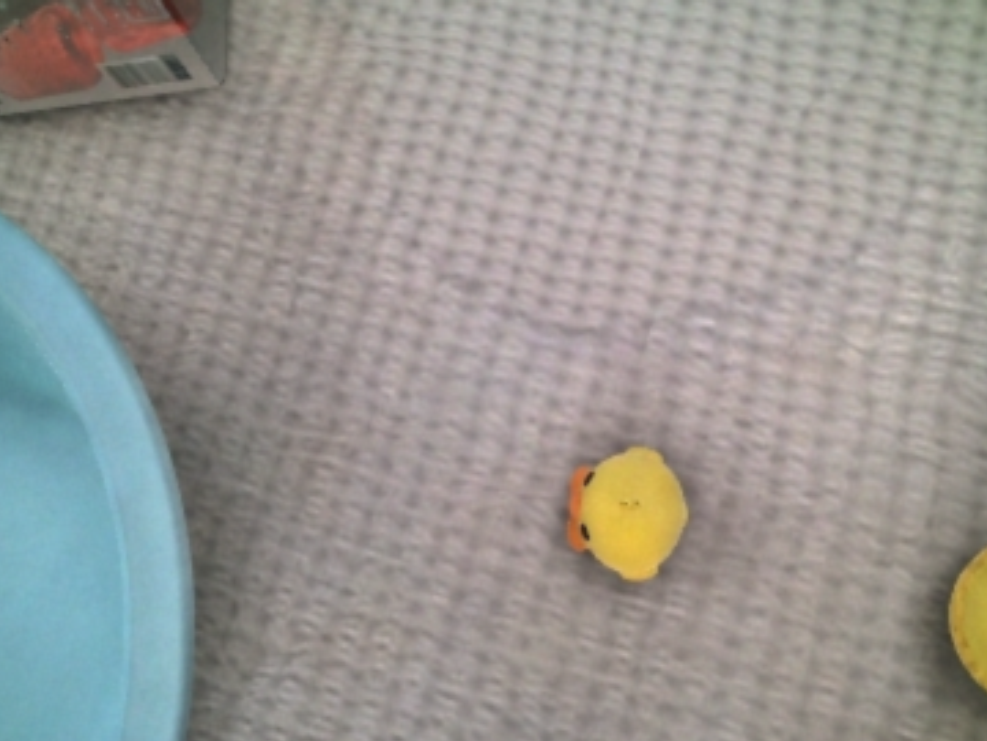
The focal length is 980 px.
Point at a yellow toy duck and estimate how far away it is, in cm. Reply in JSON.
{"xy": [631, 506], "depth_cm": 25.9}
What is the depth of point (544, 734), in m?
0.286
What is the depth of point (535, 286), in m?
0.313
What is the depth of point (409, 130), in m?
0.330
